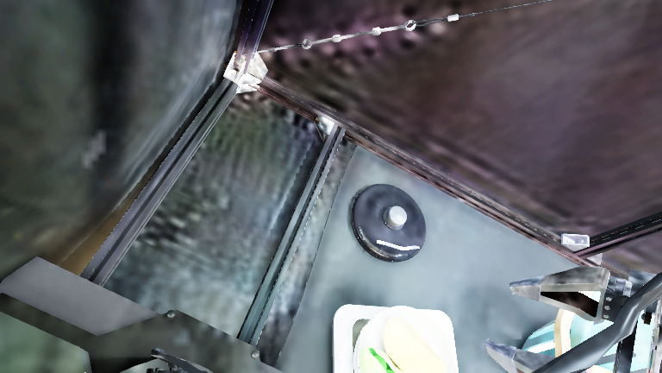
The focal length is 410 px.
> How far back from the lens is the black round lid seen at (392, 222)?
About 53.7 cm.
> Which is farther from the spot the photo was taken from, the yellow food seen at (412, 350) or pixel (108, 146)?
That's the yellow food seen at (412, 350).
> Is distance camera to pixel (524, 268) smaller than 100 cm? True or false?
True.
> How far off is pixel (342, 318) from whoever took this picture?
That's 45.0 cm.
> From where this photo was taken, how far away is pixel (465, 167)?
Pixel (465, 167) sits about 60.7 cm away.
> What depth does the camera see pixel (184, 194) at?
The depth is 48.1 cm.
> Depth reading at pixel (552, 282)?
Pixel (552, 282) sits about 37.2 cm away.
